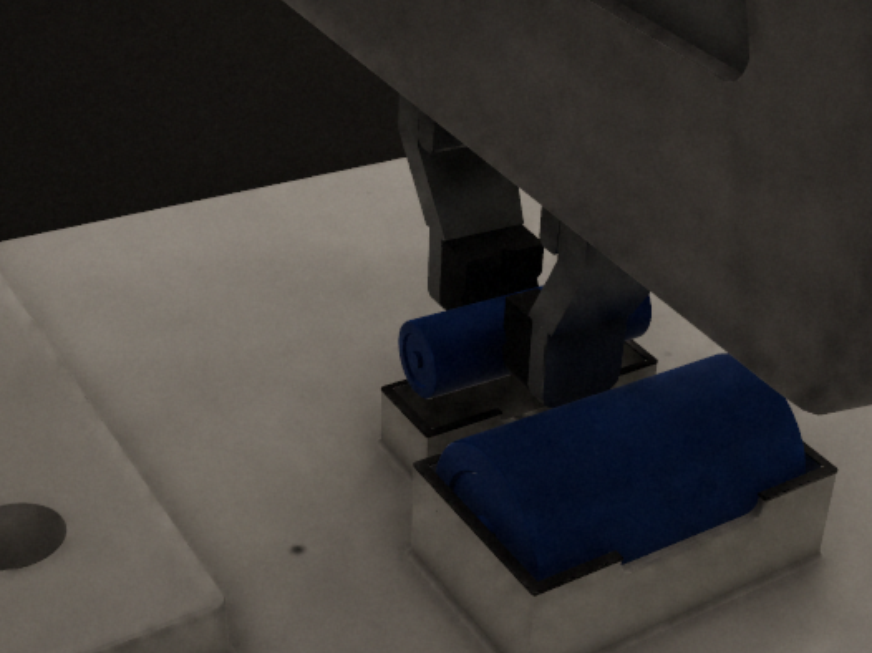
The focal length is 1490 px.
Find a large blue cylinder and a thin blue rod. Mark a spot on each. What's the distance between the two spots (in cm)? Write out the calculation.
Large blue cylinder: pixel (712, 421), depth ≈ 25.7 cm
Thin blue rod: pixel (446, 343), depth ≈ 27.4 cm
Offset across the image ≈ 5.0 cm
Depth offset = 27.4 - 25.7 = 1.7 cm
Distance = sqrt(offset across the image^2 + depth offset^2) = sqrt(5.0^2 + 1.7^2) = 5.3 cm
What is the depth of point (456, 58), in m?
0.248
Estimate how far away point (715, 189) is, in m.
0.199
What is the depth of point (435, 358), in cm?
27.2
